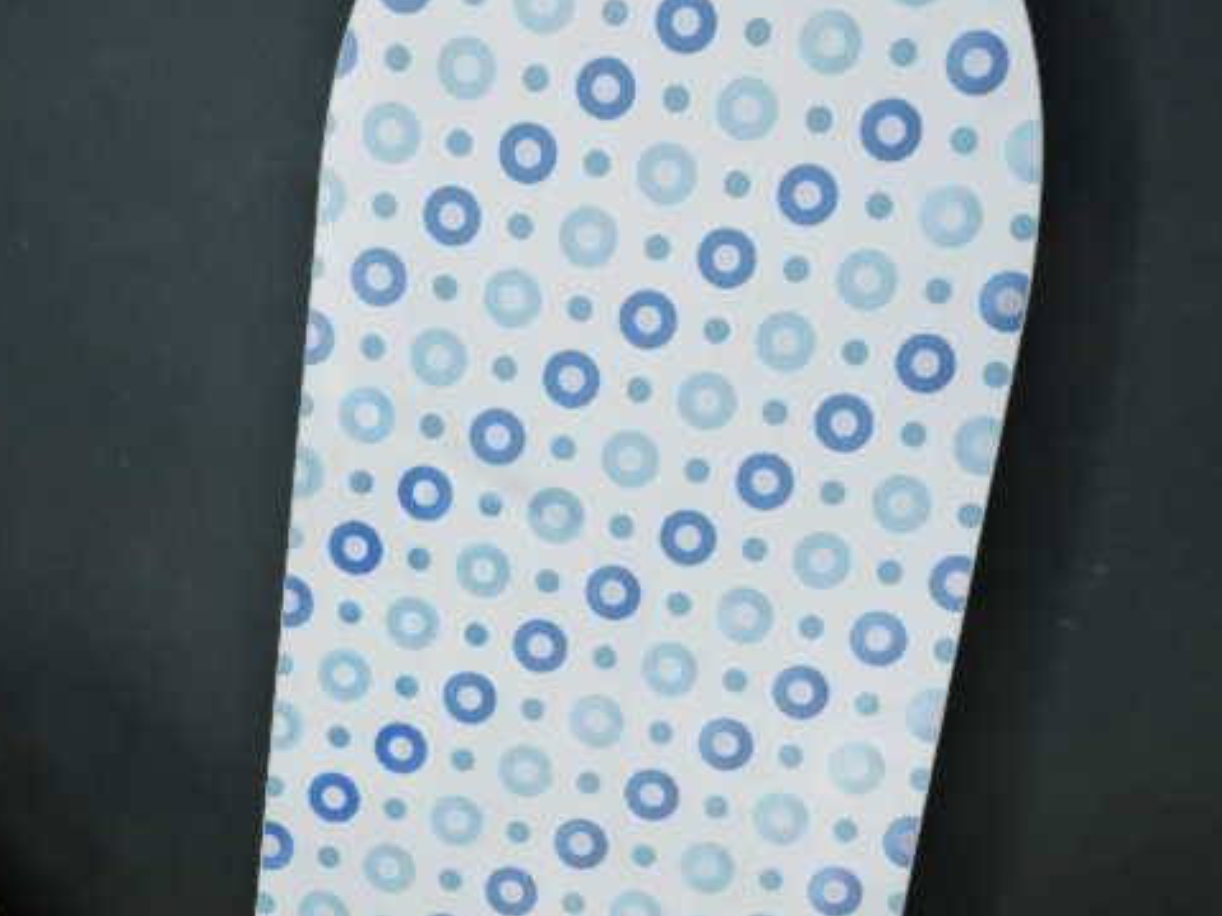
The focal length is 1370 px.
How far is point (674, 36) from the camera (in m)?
0.21
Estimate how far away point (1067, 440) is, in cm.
25.3
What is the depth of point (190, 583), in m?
0.28
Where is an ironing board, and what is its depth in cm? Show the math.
Pixel: (621, 435)
Opposite edges: (301, 410), (986, 496)
Size in the image = √((986 − 301)² + (496 − 410)²) = 690 px
True size ≈ 11.5 cm
Distance from the camera = focal length × true size ÷ size in the image = 1370 × 11.5 ÷ 690 = 22.8 cm
